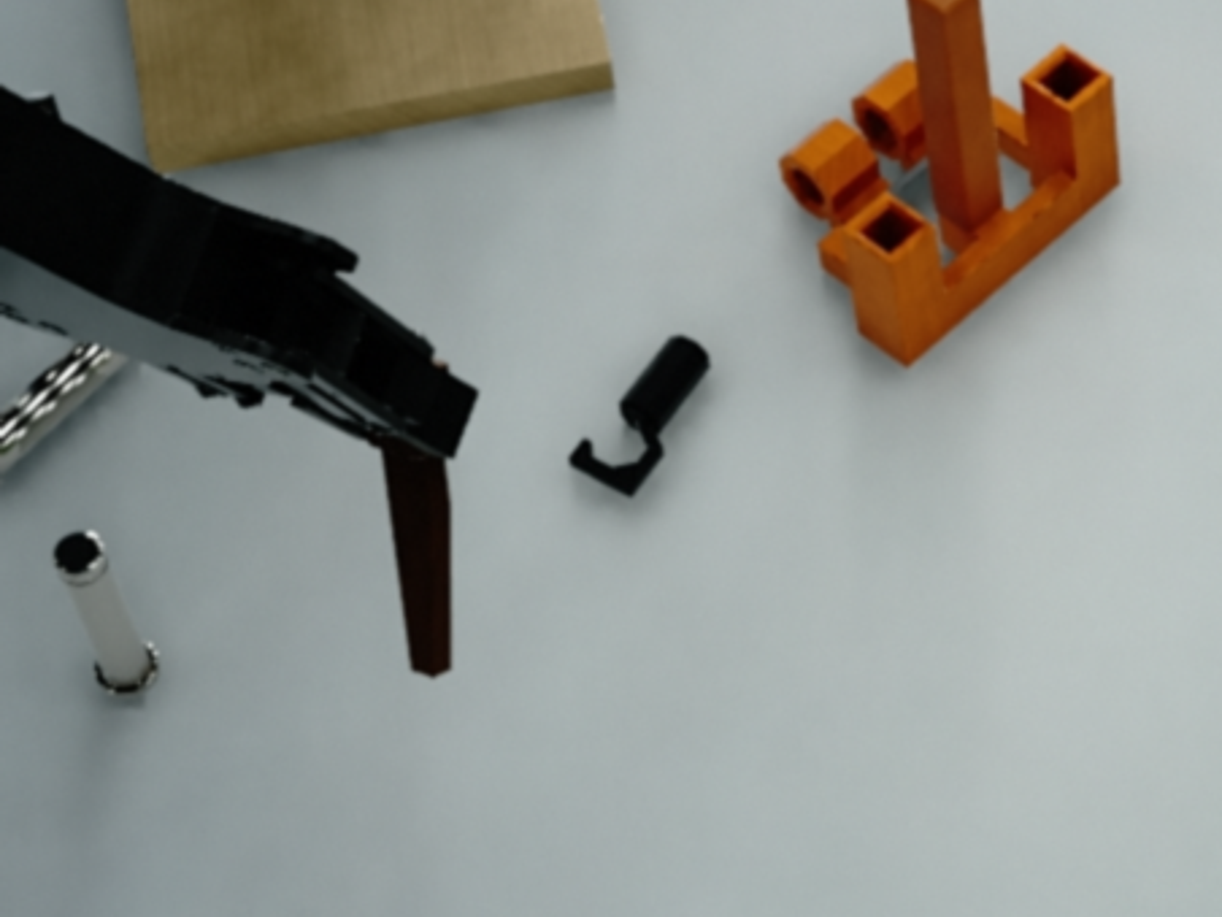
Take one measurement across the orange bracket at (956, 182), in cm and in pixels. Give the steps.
Actual span ≈ 6.5 cm
Edges: (851, 104), (1044, 248)
Span in the image = sqrt((1044 - 851)^2 + (248 - 104)^2) = 241 px
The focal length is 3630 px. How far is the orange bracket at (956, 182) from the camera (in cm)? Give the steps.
Depth = focal length * actual span / span in the image = 3630 * 6.5 / 241 = 97.9 cm
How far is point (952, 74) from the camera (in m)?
0.874
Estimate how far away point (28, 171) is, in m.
0.630
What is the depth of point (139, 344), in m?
0.683
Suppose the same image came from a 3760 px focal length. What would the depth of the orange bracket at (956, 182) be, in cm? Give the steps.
Depth = focal length * actual span / span in the image = 3760 * 6.5 / 241 = 101.4 cm
